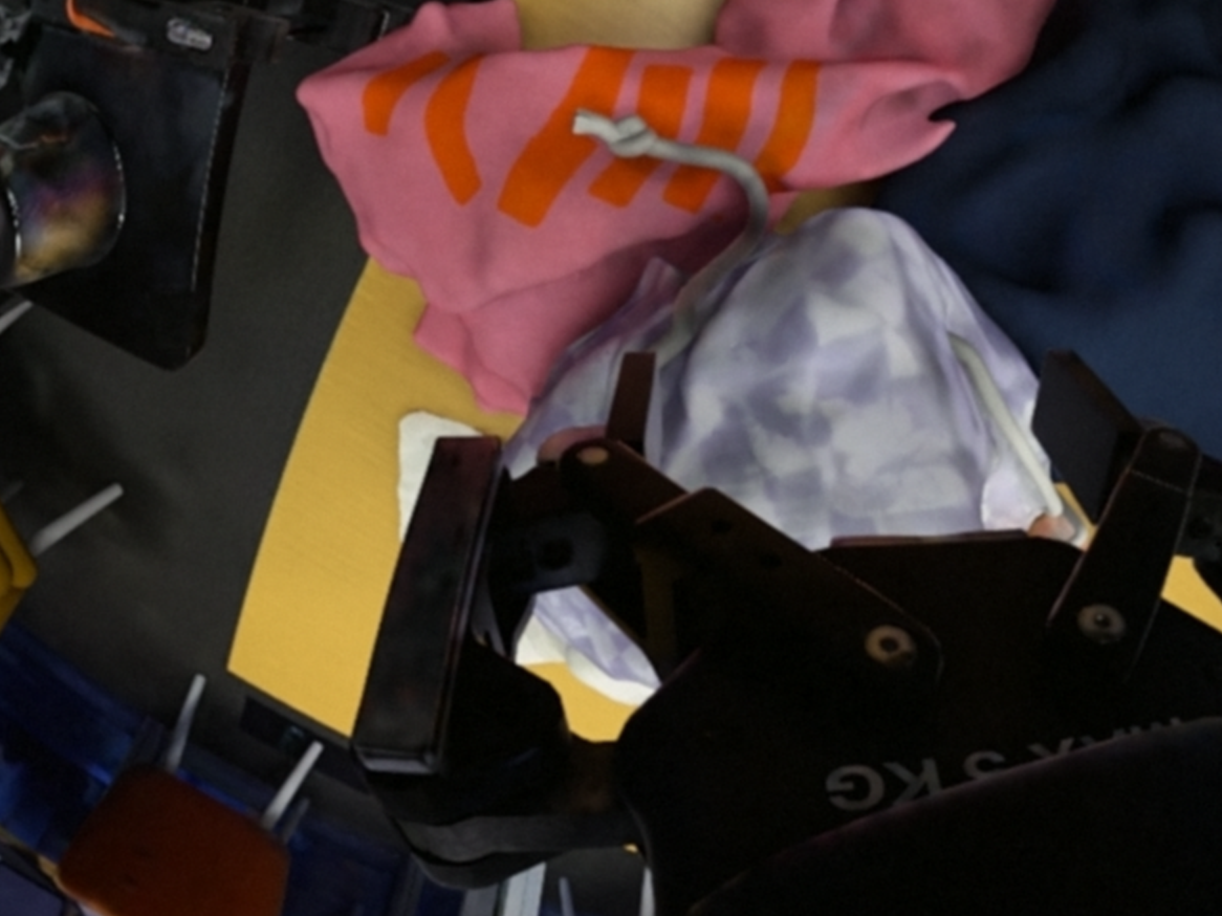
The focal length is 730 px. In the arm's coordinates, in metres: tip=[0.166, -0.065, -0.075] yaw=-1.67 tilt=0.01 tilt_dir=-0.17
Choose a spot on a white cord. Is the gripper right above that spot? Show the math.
White cord: pixel (628, 138)
Spot straight below the gripper: (836, 332)
Error right in the image ~ -0.055 m
Error up in the image ~ 0.045 m
Image right, in the arm's axes = (cos(yaw), sin(yaw)) = (cos(-1.67), sin(-1.67)) = (-0.099, -0.995)
Image up, in the arm's axes = (-sin(yaw), cos(yaw)) = (0.995, -0.099)
Move = error right * image right + error up * image up = -0.055 * (-0.099, -0.995) + 0.045 * (0.995, -0.099) = (0.050, 0.050) m
Goal = tip + move = (0.166, -0.065) + (0.050, 0.050) = (0.216, -0.015) m
Length of the move = sqrt(0.050**2 + 0.050**2) = 0.071 m
Lined up (within 0.02 m)? 0.071 >= 0.02, so no
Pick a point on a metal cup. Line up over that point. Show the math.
Metal cup: pixel (25, 176)
Spot straight below the gripper: (836, 332)
Error right in the image ~ -0.282 m
Error up in the image ~ 0.061 m
Image right, in the arm's axes = (cos(yaw), sin(yaw)) = (cos(-1.67), sin(-1.67)) = (-0.099, -0.995)
Image up, in the arm's axes = (-sin(yaw), cos(yaw)) = (0.995, -0.099)
Move = error right * image right + error up * image up = -0.282 * (-0.099, -0.995) + 0.061 * (0.995, -0.099) = (0.089, 0.275) m
Goal = tip + move = (0.166, -0.065) + (0.089, 0.275) = (0.255, 0.210) m
Length of the move = sqrt(0.089**2 + 0.275**2) = 0.289 m
Lined up before moving (within 0.02 m)? 0.289 >= 0.02, so no
